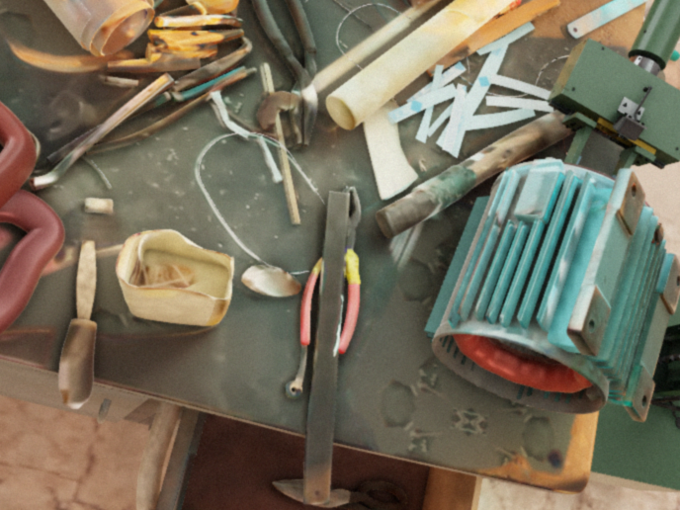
From where the picture was taken, the teal motor housing located at <539, 295> is about 765 millimetres away.
distance from the cream rod located at <437, 34> to the spot at <178, 26> is roughly 291 millimetres
In this image, the depth of the cream rod located at <437, 34> is roughly 945 millimetres.
In camera coordinates, the strip located at <524, 30> has a depth of 1050 millimetres.
Of the spot at <587, 25> and the pliers located at <304, 79>, the one in front from the camera's view is the pliers located at <304, 79>.
The spot at <113, 15> appears at a camera distance of 803 millimetres.
The teal motor housing located at <539, 295> lies at a distance from the pliers located at <304, 79> of about 360 millimetres.
